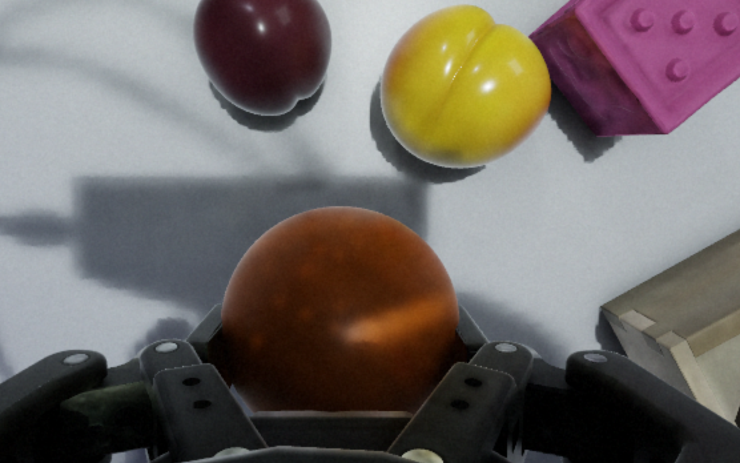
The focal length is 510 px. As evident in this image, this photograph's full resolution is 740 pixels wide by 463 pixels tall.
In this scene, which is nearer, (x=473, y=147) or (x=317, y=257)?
(x=317, y=257)

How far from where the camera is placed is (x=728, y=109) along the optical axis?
231 millimetres

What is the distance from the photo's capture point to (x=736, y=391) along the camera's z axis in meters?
0.20

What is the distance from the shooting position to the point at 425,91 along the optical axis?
0.562 ft

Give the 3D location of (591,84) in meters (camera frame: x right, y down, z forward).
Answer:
(0.086, -0.057, 0.201)

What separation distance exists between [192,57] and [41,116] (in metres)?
0.07

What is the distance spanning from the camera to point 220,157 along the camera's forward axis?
8.85 inches

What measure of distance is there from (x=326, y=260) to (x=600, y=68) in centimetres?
12.9

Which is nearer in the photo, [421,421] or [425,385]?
[421,421]

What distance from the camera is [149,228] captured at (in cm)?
22.9

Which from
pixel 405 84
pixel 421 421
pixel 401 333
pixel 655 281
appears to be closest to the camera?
pixel 421 421

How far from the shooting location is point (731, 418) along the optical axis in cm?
19.7

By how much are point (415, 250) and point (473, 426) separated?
6.6 cm

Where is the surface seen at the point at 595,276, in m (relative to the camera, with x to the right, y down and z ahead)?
(0.104, 0.020, 0.241)

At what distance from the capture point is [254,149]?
0.738 ft

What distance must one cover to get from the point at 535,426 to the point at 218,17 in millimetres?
155

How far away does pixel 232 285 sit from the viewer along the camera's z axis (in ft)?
0.47

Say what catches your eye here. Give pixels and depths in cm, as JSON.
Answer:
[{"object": "dark red plum", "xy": [252, 9], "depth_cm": 16.9}, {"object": "yellow fruit", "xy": [482, 69], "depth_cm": 16.6}]
